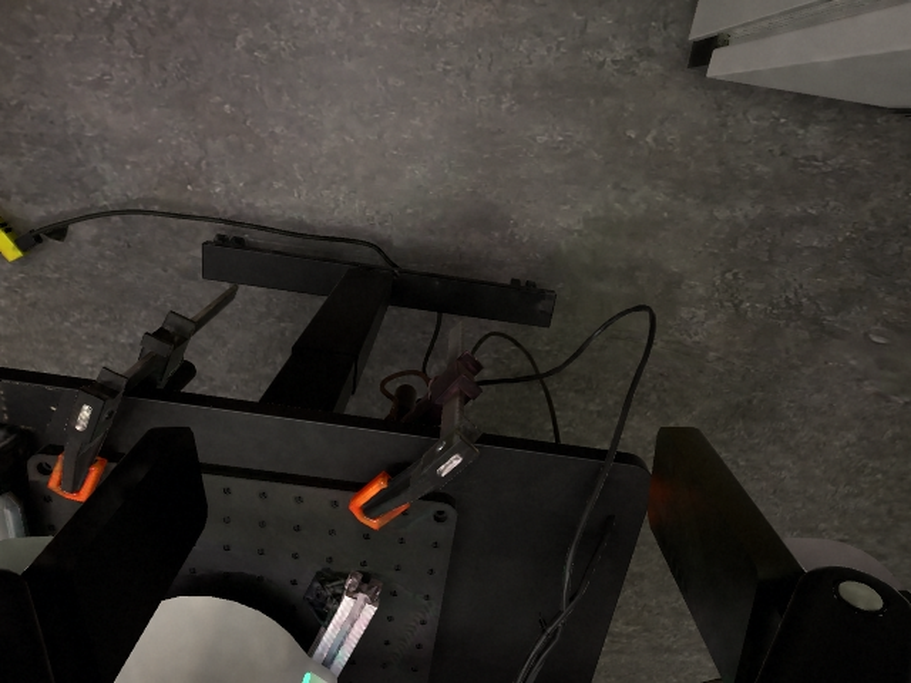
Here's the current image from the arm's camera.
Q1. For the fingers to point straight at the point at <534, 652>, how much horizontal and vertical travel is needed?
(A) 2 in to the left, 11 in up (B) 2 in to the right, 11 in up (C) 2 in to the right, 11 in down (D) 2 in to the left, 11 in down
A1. C

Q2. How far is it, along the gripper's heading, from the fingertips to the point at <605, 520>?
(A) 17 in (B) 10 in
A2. B

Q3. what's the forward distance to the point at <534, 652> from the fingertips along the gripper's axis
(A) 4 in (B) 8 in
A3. B

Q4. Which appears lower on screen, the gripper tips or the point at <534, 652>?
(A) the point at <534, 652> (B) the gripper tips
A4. A

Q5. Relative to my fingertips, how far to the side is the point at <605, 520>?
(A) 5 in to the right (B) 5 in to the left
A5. A

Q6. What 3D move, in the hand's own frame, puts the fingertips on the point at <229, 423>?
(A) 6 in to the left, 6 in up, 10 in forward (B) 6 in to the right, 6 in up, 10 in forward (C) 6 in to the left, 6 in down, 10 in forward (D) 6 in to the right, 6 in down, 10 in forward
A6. C

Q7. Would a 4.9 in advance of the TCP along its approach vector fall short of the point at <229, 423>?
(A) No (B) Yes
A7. B

